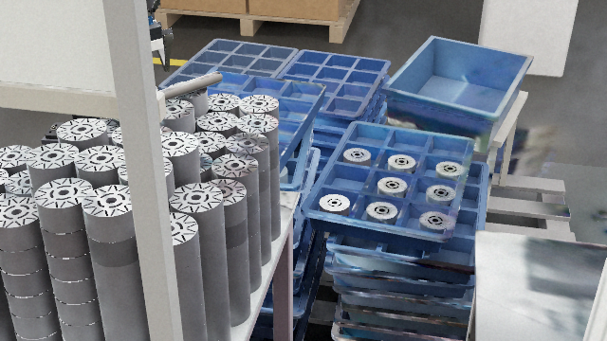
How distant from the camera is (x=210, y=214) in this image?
3.235 ft

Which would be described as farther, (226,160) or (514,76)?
(514,76)

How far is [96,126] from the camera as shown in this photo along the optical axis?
3.666ft

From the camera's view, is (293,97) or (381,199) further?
(293,97)

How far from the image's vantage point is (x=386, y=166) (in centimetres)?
199.4

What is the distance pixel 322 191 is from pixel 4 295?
0.921 meters

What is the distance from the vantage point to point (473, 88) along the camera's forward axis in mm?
2594

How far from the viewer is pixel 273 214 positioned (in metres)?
1.357

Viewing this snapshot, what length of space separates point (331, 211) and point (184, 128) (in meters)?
0.590

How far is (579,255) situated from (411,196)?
19.68 inches

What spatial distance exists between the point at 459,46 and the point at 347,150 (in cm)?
85.0

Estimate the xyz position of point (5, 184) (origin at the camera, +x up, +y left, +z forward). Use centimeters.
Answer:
(-2.2, 46.9, 113.3)

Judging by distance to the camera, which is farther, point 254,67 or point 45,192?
point 254,67

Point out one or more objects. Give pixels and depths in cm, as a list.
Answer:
- stacked core (27, 288): 101.9 cm

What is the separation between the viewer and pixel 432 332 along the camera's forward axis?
1818mm

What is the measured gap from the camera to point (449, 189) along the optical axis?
1817 millimetres

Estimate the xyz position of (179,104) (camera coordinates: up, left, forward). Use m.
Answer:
(0.116, 0.218, 1.269)

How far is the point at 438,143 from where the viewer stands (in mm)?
2072
